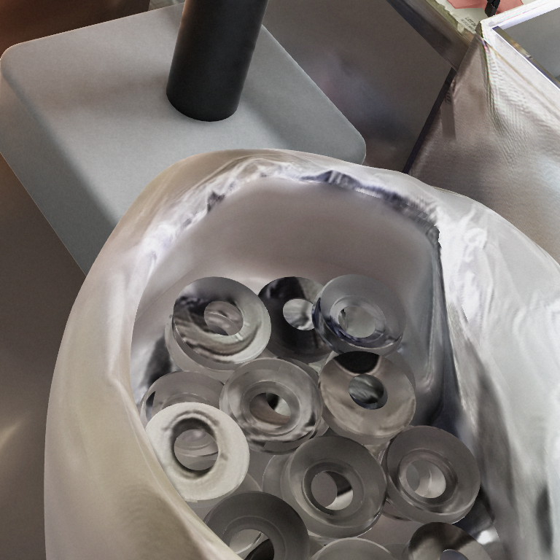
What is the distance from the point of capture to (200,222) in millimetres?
1377

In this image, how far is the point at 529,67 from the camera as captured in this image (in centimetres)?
144.7

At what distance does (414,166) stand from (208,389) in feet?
1.656

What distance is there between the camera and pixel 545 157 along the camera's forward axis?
1484mm

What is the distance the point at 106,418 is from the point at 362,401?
1.466ft

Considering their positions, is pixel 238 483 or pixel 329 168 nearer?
pixel 238 483

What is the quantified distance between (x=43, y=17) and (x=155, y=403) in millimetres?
984

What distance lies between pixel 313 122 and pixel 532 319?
2.429ft

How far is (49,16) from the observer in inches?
82.19

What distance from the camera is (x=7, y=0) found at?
1.993 metres

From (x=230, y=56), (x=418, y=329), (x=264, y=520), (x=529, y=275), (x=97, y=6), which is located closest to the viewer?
(x=264, y=520)

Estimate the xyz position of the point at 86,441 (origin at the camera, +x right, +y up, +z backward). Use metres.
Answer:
(-0.200, -0.167, -1.148)

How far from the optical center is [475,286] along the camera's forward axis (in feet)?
4.496

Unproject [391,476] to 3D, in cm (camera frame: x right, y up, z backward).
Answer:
(13.9, -24.6, -138.7)

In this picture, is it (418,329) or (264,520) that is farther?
(418,329)

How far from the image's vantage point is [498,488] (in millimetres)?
1372

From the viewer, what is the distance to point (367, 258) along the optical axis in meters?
1.572
